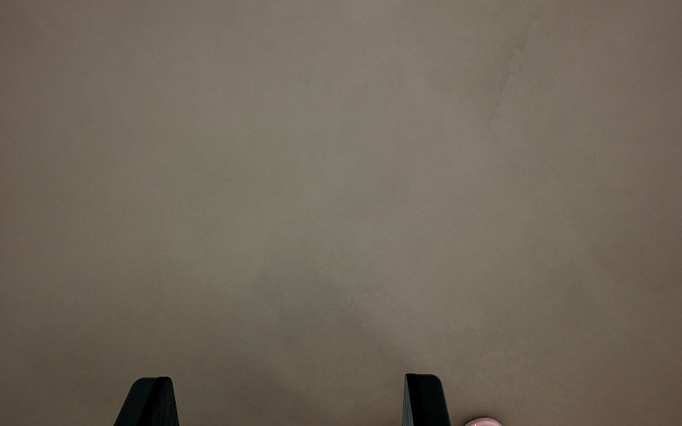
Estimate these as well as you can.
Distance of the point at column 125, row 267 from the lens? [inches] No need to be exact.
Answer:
10in
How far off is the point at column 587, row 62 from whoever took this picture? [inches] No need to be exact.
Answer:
10in
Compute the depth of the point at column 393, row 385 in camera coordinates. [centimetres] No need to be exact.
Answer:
32cm
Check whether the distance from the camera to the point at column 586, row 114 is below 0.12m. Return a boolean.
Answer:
false
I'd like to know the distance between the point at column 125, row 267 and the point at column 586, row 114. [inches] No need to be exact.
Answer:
9in
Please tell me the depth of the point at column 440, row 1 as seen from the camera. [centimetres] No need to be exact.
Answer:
24cm
